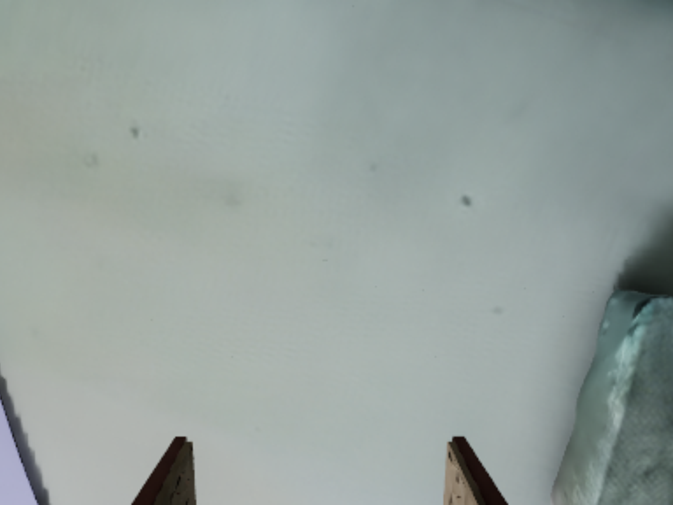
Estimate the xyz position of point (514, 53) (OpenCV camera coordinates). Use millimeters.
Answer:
(68, -76, 168)

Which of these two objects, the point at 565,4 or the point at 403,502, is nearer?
the point at 565,4

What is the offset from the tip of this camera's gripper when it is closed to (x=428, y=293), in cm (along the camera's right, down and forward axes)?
(4.3, -5.0, 4.8)

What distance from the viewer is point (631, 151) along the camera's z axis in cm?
17.2

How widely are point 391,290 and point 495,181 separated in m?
0.059

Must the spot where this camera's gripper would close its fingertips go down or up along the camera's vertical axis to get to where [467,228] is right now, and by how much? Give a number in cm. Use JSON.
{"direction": "up", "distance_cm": 7.7}

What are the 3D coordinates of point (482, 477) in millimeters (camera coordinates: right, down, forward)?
(38, 59, 114)

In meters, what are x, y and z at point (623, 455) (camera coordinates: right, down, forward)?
(0.101, 0.072, 0.158)

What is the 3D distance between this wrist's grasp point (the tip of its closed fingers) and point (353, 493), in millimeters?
73

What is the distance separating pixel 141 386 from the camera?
0.189m

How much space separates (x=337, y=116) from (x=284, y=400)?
0.121m

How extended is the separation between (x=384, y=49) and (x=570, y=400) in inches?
6.35

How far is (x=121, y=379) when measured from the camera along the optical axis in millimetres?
189

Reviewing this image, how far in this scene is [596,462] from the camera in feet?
0.528

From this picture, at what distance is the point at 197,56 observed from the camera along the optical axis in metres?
0.171

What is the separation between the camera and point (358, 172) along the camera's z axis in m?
0.175

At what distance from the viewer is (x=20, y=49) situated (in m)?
0.173

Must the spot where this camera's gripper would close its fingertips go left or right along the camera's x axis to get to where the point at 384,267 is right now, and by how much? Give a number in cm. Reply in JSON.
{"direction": "right", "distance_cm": 2.5}

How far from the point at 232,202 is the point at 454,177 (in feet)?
0.297

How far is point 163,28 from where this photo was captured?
17.0cm

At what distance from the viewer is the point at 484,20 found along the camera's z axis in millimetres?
167

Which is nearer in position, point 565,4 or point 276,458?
point 565,4

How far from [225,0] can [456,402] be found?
0.617 ft

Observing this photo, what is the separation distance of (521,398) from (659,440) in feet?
0.151
